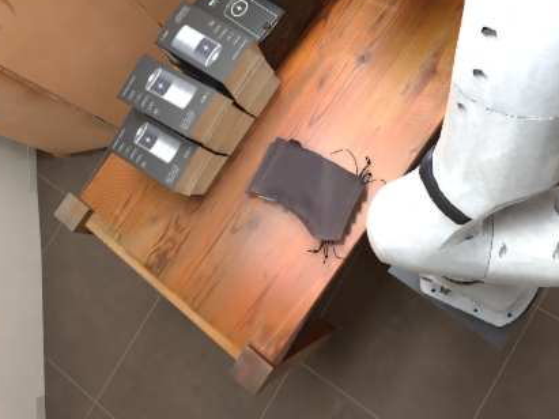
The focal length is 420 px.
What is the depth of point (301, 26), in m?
0.926
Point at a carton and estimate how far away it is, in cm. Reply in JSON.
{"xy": [299, 23], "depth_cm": 91.6}
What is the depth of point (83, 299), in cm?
176.7
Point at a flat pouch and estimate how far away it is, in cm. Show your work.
Position in the image: (274, 147)
Edge pixels: (248, 193), (275, 142)
Apparent size = √((275 - 248)² + (193 - 142)²) = 58 px
Real size ≈ 12.0 cm
Depth = focal length × real size / apparent size = 420 × 12.0 / 58 = 86.9 cm
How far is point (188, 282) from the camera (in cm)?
90.1
